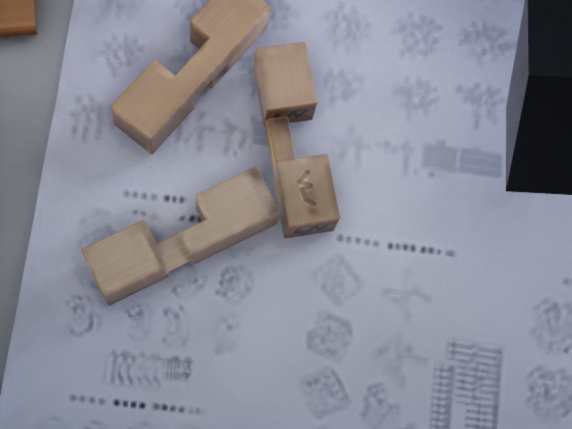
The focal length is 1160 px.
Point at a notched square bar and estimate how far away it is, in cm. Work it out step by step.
Pixel: (246, 203)
Endpoints: (94, 277), (269, 192)
Size in pixels = √((269 − 94)² + (277 − 192)²) = 195 px
Actual size ≈ 6.9 cm
Distance = focal length × actual size / size in pixels = 1160 × 6.9 / 195 = 41.0 cm
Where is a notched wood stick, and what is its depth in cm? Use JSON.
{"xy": [213, 35], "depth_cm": 43.2}
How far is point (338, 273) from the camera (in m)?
0.43
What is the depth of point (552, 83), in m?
0.23
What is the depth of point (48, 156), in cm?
43.6
